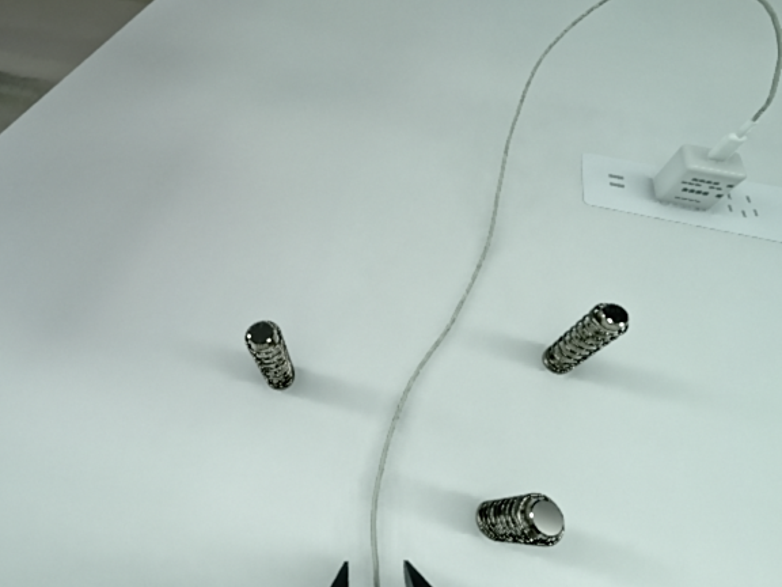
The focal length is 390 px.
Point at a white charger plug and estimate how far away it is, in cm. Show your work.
Pixel: (691, 171)
Edges: (694, 145), (732, 190)
Size in pixels = √((732 − 694)² + (190 − 145)²) = 59 px
Real size ≈ 3.8 cm
Distance = focal length × real size / size in pixels = 390 × 3.8 / 59 = 25.1 cm
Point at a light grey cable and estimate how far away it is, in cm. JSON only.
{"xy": [460, 303], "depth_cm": 23.6}
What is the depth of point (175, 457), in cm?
19.4
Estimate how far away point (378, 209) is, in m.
0.280
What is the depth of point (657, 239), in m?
0.266
